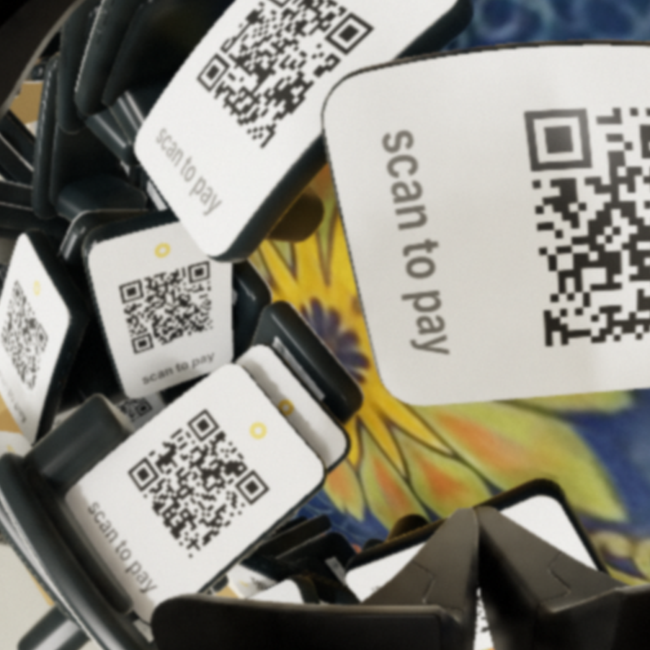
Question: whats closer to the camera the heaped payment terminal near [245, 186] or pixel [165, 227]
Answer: heaped payment terminal near [245, 186]

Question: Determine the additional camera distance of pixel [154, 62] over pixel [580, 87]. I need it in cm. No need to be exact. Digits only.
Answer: 15

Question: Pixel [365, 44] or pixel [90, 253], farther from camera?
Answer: pixel [90, 253]

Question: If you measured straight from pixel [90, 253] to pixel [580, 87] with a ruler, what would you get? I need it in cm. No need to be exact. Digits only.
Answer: 26

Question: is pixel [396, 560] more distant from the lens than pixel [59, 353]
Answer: nope

